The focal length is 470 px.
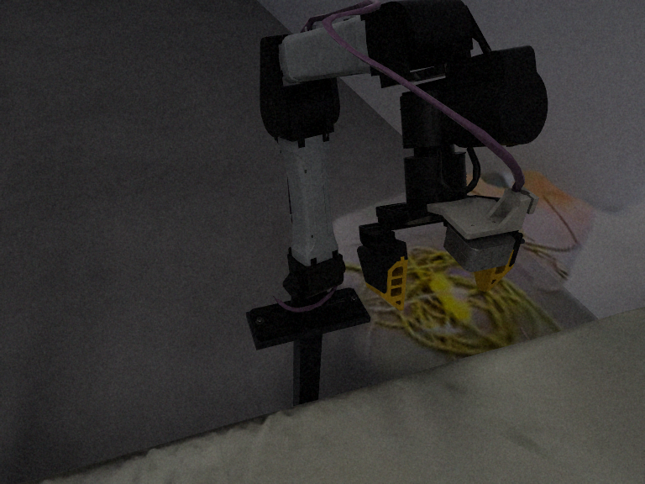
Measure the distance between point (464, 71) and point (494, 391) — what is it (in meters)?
0.550

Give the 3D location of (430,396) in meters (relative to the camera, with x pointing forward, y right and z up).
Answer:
(0.730, 0.168, -0.240)

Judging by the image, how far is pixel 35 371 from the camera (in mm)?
1262

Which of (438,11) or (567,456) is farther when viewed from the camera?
(567,456)

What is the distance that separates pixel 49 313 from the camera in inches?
56.19

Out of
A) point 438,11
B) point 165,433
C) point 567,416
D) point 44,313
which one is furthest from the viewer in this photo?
point 44,313

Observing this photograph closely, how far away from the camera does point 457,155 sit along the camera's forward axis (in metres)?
0.419

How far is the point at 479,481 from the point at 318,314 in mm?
340

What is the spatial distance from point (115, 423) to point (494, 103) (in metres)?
1.170

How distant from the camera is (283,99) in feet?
1.936

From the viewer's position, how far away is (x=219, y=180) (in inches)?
82.56

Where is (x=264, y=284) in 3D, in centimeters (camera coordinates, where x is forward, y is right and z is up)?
(157.3, -19.3, -14.3)

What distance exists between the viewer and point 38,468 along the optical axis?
1.060 meters

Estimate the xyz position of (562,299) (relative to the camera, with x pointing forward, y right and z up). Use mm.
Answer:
(1578, 809, -194)

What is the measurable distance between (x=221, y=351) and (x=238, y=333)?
0.268ft

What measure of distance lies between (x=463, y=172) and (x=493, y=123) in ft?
0.277

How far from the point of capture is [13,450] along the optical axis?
108.9 centimetres

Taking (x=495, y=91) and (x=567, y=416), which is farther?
(x=567, y=416)

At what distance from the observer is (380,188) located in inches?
82.71

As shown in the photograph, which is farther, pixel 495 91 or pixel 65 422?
pixel 65 422

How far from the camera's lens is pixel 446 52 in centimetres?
40.7

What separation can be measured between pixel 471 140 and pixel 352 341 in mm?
1084

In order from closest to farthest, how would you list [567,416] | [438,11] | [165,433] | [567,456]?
[438,11] → [567,456] → [567,416] → [165,433]
